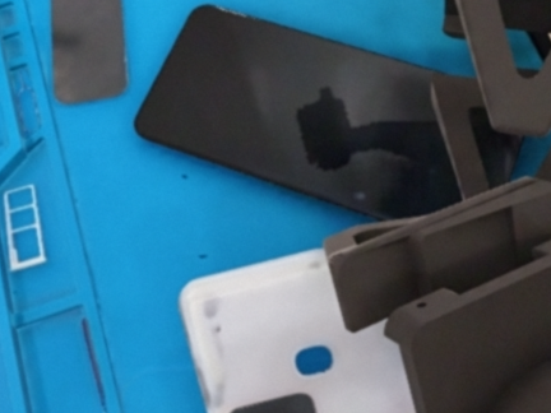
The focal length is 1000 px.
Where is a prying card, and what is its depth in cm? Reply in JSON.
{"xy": [91, 68], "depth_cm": 47.2}
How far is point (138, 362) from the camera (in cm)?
40.3
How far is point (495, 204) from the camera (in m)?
0.264
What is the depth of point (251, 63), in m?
0.456
